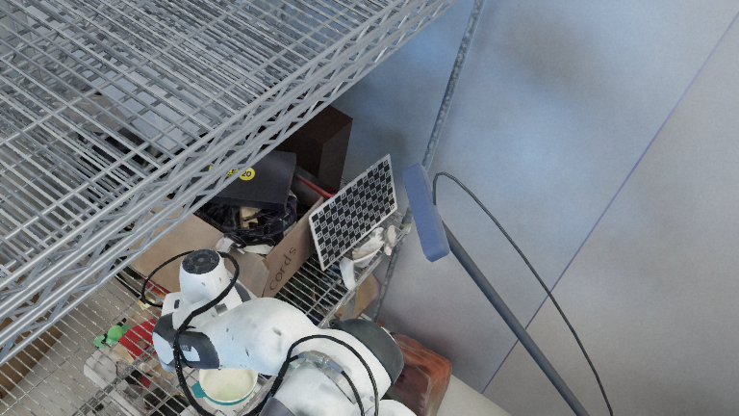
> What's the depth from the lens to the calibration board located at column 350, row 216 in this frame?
1.75 m
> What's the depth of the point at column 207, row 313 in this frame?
1.19 m
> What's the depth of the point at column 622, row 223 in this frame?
1.62 m
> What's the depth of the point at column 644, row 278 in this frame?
1.68 m
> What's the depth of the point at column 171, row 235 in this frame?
1.57 m
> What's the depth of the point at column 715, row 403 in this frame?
1.79 m
